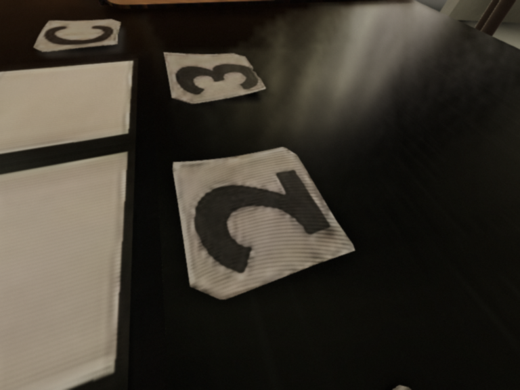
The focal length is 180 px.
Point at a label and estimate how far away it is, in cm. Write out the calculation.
Pixel: (261, 204)
Edges: (182, 233), (330, 211)
Apparent size = √((330 − 182)² + (233 − 211)²) = 150 px
True size ≈ 6.1 cm
Distance = focal length × true size / apparent size = 180 × 6.1 / 150 = 7.3 cm
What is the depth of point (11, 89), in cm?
11.5
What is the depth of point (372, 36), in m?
0.187
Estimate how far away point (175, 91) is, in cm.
12.0
